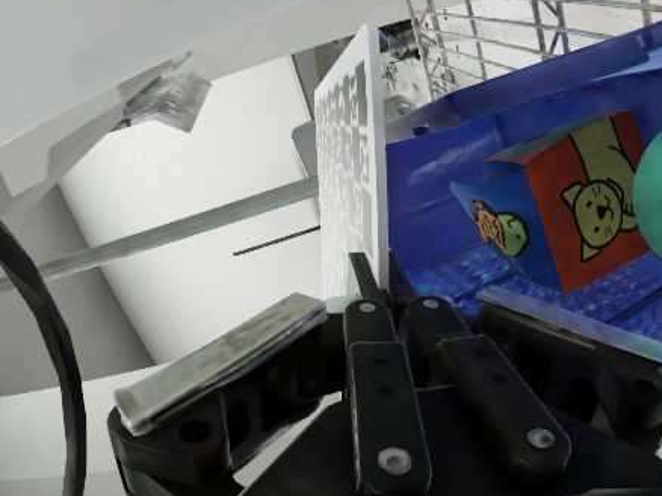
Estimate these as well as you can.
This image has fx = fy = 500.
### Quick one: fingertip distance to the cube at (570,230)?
The gap from the gripper tips to the cube at (570,230) is around 12.0 cm.

